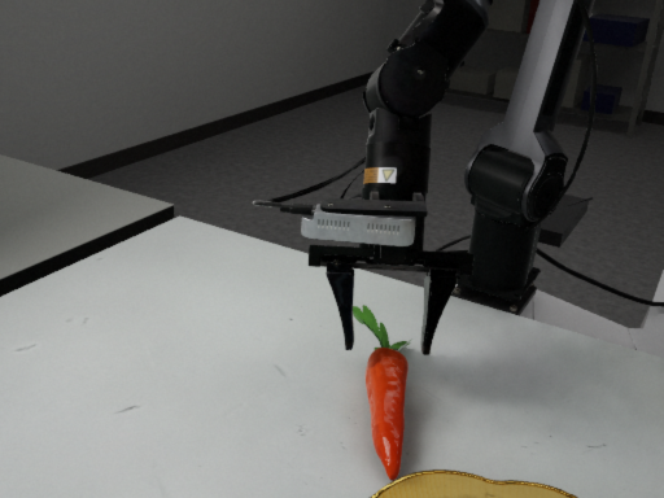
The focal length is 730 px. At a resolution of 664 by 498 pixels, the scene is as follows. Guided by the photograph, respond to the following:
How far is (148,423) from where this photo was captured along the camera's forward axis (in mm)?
610

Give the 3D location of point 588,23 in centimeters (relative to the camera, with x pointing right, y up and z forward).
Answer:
(22.0, 19.3, 62.3)

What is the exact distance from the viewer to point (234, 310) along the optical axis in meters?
0.790

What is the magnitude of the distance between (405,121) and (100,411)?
0.360 meters

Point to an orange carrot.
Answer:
(387, 427)

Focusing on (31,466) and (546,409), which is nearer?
(31,466)

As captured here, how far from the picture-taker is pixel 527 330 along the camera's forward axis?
0.783 m

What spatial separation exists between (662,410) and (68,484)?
1.685ft

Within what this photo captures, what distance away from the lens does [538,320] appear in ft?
2.728

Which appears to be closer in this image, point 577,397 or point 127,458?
point 127,458

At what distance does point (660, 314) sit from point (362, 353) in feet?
1.779

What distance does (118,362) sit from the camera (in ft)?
2.261

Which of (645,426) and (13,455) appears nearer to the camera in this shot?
(13,455)

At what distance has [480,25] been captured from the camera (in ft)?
2.095

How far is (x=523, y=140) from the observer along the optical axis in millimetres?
768

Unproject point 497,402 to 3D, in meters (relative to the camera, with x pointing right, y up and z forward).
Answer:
(0.151, -0.140, 0.661)

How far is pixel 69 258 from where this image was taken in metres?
0.922

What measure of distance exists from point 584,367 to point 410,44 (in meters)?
0.359
